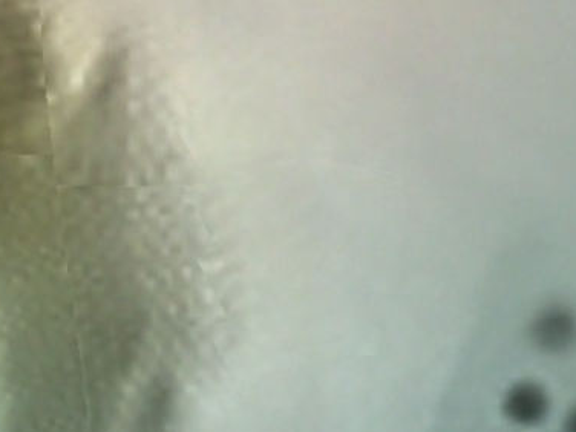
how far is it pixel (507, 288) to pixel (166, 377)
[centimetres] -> 2.2
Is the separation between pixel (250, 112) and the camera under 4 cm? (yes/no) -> no
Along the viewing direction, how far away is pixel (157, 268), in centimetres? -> 9.6
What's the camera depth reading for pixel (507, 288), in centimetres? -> 9.8
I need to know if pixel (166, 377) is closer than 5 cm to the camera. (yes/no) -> no
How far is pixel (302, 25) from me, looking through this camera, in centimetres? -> 9.4
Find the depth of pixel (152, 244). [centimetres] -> 9.5
